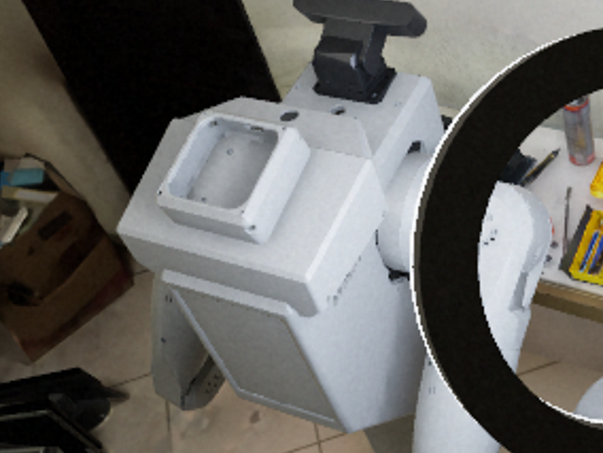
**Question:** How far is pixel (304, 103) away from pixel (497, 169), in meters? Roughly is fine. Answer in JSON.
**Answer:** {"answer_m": 0.7}

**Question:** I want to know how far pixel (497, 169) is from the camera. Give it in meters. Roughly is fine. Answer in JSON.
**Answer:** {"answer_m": 0.7}

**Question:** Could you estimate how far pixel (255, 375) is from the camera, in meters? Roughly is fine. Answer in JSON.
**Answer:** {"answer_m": 1.4}

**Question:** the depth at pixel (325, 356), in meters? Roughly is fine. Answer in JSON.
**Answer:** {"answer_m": 1.2}

